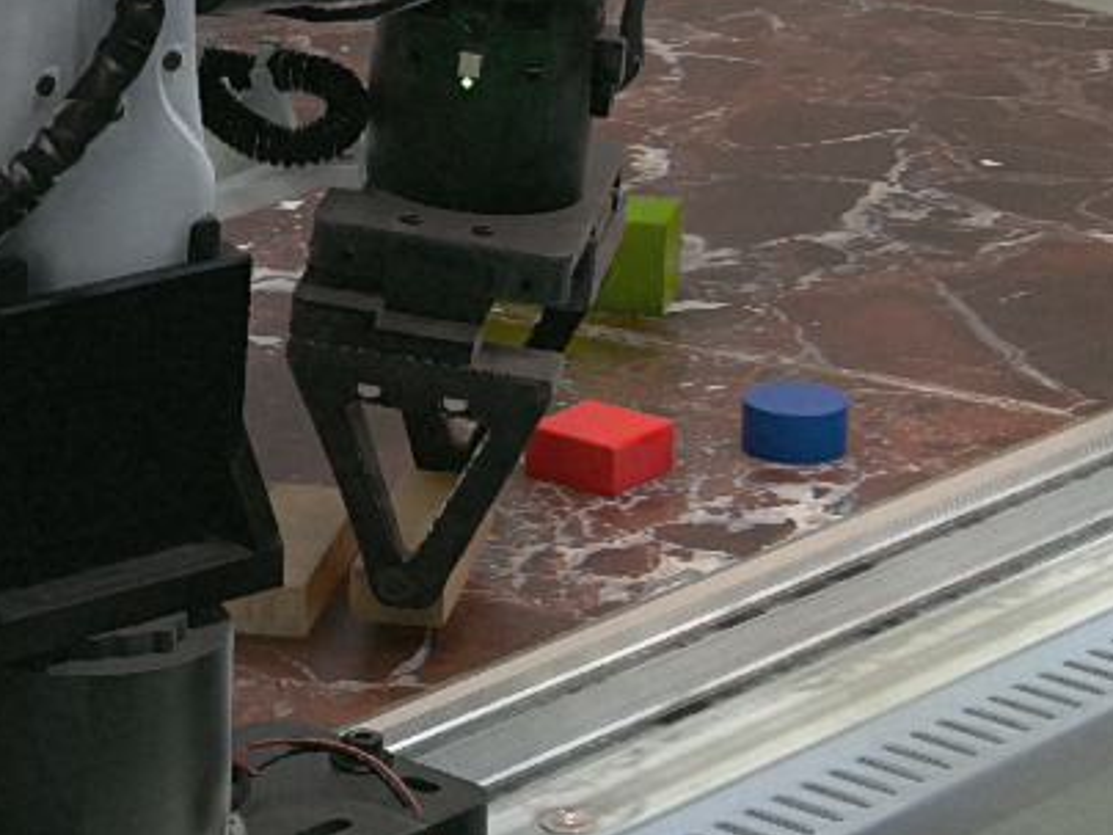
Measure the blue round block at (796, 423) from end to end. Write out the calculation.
Real span ~ 3.0 cm
Opposite edges: (741, 423), (847, 423)
Span in the image = 847 - 741 = 106 px
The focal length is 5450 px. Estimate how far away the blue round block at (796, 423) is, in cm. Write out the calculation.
Distance = focal length * real span / span in the image = 5450 * 3.0 / 106 = 154.2 cm
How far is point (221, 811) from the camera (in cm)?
117.1
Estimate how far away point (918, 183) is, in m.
1.806
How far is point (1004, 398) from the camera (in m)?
1.594
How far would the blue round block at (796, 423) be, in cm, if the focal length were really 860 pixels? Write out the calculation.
Distance = focal length * real span / span in the image = 860 * 3.0 / 106 = 24.3 cm
